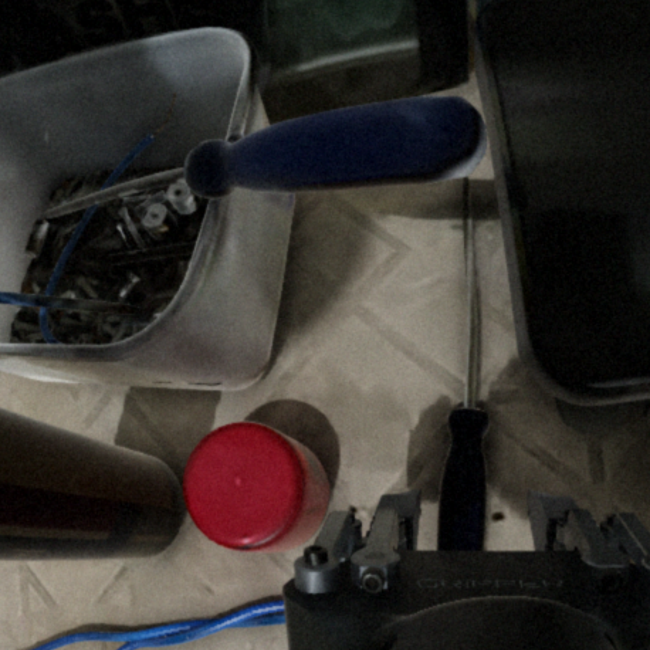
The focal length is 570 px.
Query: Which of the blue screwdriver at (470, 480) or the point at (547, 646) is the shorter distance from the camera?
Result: The point at (547, 646) sits closer.
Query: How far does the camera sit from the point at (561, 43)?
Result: Around 31.6 centimetres.
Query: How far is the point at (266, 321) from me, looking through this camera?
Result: That's 26.9 centimetres.
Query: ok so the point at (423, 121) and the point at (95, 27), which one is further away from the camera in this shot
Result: the point at (95, 27)
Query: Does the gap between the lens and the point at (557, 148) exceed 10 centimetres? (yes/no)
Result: yes
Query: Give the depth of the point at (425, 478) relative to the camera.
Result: 25.1 centimetres, roughly.
